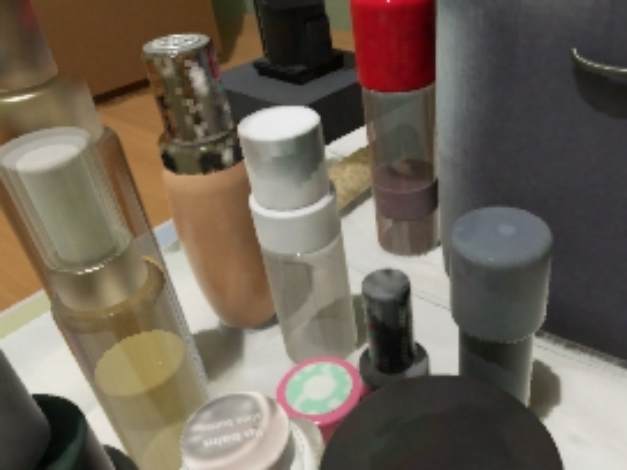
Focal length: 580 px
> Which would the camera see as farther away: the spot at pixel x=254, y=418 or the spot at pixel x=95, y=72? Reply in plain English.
Of the spot at pixel x=254, y=418 and the spot at pixel x=95, y=72, the more remote from the camera is the spot at pixel x=95, y=72.
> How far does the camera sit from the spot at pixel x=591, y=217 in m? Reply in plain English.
From where the picture was taken, the spot at pixel x=591, y=217 is about 0.192 m away.
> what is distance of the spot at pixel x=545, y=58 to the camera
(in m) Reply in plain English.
The z-distance from the camera to the spot at pixel x=545, y=58 is 0.176 m.
